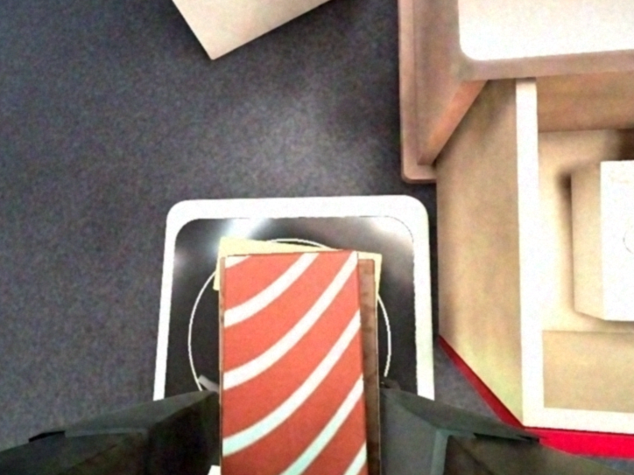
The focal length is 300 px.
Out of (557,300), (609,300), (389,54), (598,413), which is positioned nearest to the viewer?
(598,413)

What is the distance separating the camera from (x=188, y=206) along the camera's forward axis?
0.552ft

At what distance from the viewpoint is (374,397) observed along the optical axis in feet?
0.21

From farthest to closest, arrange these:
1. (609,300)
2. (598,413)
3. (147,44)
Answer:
(147,44) → (609,300) → (598,413)

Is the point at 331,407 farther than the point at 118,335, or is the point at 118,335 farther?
the point at 118,335

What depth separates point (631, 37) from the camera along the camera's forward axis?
7.4 centimetres

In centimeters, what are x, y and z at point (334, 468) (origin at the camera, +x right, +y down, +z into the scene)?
(0.3, 4.1, 5.4)

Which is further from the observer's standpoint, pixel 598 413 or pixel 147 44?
pixel 147 44

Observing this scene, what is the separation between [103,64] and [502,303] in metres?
0.30

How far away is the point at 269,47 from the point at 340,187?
11.3 cm

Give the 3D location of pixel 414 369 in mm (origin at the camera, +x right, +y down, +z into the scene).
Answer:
(45, 62, 143)

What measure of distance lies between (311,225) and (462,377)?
0.392 feet

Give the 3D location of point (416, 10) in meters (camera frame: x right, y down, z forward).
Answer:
(0.057, -0.131, 0.176)

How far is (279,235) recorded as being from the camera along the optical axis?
15.9 centimetres

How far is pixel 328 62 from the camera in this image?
0.20 m

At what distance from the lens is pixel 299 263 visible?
0.06 meters

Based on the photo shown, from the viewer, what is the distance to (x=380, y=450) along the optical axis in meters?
0.07

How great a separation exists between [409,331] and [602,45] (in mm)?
118

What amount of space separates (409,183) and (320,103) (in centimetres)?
7.9

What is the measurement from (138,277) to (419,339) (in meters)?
0.18

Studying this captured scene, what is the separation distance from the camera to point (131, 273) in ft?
0.67

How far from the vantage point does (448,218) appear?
0.503 feet
